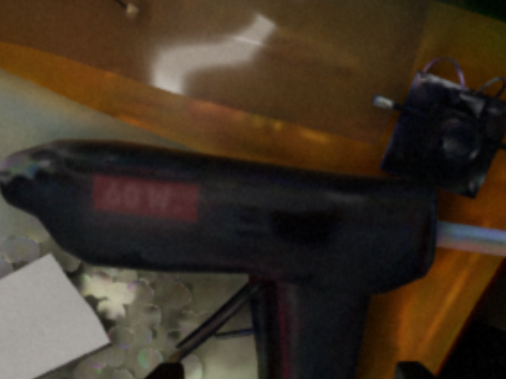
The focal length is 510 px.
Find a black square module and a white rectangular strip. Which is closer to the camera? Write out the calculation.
Black square module: pixel (455, 118), depth ≈ 18.9 cm
White rectangular strip: pixel (36, 324), depth ≈ 24.9 cm
Comparison: 18.9 < 24.9
Closer: black square module
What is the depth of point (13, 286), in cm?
24.3
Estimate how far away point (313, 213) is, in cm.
18.5
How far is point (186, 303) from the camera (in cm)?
24.1
